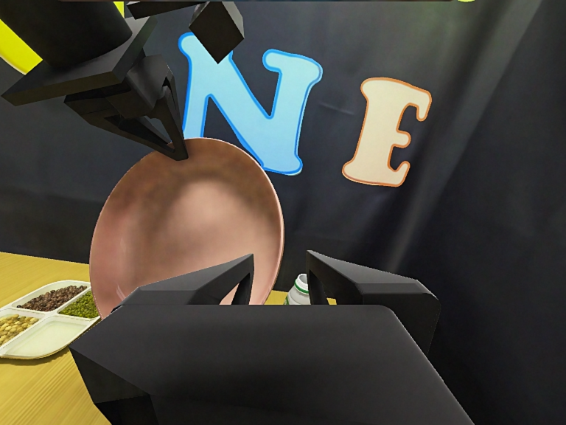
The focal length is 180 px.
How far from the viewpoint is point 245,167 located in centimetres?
19.2

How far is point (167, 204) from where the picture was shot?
21.5 centimetres

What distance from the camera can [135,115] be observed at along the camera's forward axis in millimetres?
123

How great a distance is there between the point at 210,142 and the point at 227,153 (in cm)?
1.9

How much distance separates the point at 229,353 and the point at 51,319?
0.56 metres

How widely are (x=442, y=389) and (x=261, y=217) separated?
16.5cm

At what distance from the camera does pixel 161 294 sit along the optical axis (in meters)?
0.05

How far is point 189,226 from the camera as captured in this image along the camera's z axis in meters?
0.20

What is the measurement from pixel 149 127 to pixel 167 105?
2.49 inches

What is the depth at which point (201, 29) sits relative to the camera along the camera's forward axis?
0.11 meters

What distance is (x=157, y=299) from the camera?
0.04 m

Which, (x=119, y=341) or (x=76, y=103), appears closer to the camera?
(x=119, y=341)

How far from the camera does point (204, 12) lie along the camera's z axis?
0.10m

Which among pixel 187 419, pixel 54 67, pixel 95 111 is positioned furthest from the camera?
pixel 95 111

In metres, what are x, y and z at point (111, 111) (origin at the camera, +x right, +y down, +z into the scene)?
(-0.129, -0.076, 0.136)

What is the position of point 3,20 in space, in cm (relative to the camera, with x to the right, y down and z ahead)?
(-14.7, -10.1, 9.5)
